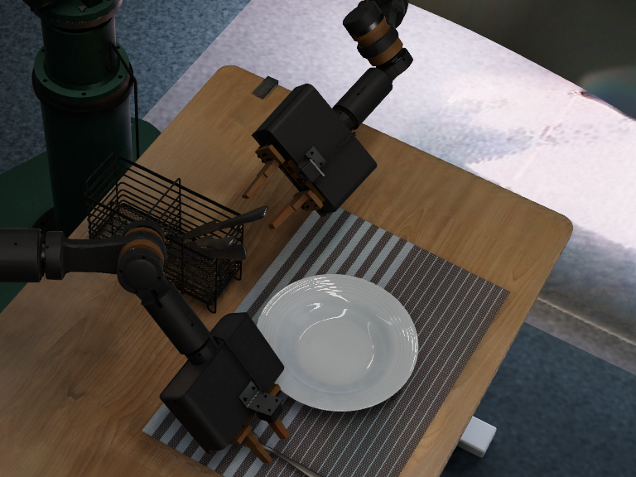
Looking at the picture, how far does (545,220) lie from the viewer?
1.866 m

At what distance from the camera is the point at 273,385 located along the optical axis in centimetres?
156.1

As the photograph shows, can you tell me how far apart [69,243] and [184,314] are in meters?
0.153

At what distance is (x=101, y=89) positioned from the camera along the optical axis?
1.851m

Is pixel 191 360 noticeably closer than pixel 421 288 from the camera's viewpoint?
Yes

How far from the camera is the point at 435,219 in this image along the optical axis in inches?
72.87

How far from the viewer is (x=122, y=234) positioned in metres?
1.518

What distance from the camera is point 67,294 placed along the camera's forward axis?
172.3cm

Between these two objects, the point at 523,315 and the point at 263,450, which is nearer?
the point at 263,450

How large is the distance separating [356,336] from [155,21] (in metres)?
1.458

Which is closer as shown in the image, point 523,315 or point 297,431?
point 297,431

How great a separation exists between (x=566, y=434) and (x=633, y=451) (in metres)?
0.126

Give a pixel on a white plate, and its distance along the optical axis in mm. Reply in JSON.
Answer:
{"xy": [366, 342], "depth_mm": 1698}

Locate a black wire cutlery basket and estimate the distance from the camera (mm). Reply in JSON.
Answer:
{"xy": [193, 295], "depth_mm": 1697}

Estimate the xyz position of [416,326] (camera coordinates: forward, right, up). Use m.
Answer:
(1.730, 0.131, -0.118)

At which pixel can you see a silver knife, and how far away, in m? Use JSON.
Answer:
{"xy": [256, 216], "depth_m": 1.573}

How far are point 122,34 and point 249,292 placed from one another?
4.374 feet

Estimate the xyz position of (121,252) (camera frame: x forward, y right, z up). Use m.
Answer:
(1.475, -0.223, -0.015)

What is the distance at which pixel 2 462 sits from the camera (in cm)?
156.5

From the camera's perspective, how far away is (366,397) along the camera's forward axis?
161.9 cm
